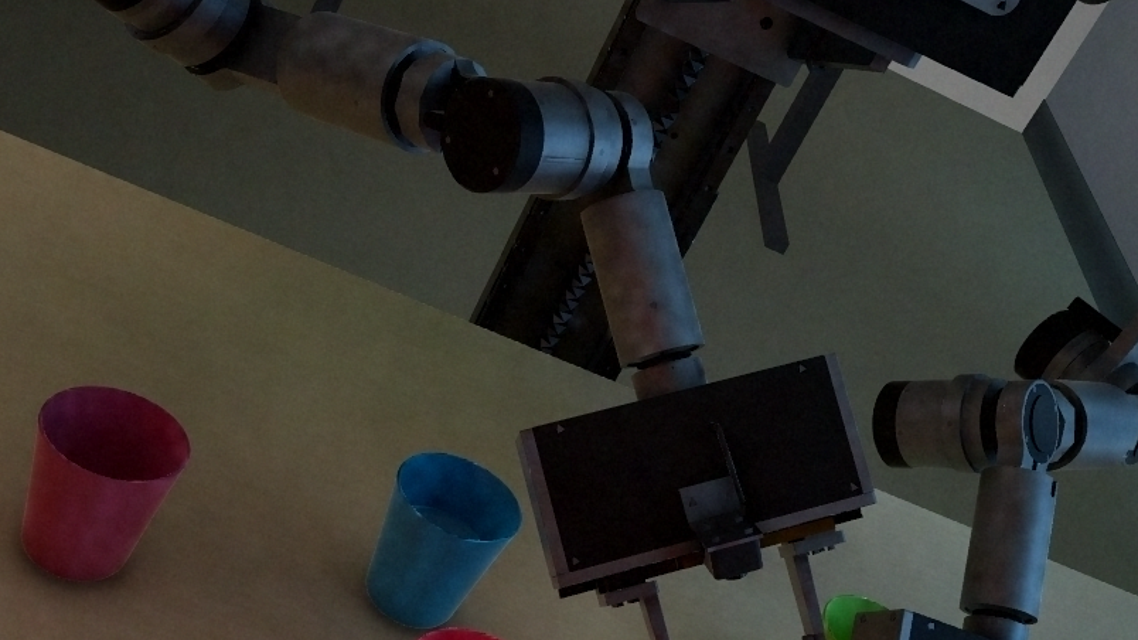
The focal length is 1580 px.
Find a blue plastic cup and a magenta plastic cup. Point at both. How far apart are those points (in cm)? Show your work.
Blue plastic cup: at (429, 526), depth: about 87.0 cm
Magenta plastic cup: at (106, 496), depth: about 78.7 cm
Offset in the image plane: about 15.1 cm
Depth offset = 87.0 - 78.7 = 8.3 cm
Distance = sqrt(offset in the image plane^2 + depth offset^2) = sqrt(15.1^2 + 8.3^2) = 17.2 cm
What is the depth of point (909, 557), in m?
1.260
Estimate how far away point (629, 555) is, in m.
0.748
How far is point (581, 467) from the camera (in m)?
0.751
